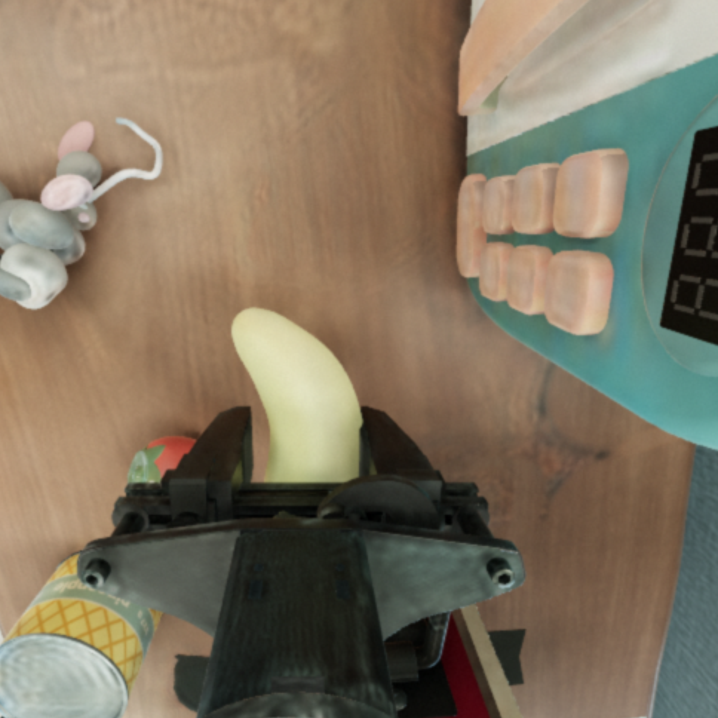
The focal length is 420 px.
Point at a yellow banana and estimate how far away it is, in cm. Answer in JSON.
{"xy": [321, 393], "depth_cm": 12.8}
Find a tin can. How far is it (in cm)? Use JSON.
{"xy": [60, 650], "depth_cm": 18.5}
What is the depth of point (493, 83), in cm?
11.2
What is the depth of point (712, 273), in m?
0.063
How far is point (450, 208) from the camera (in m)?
0.177
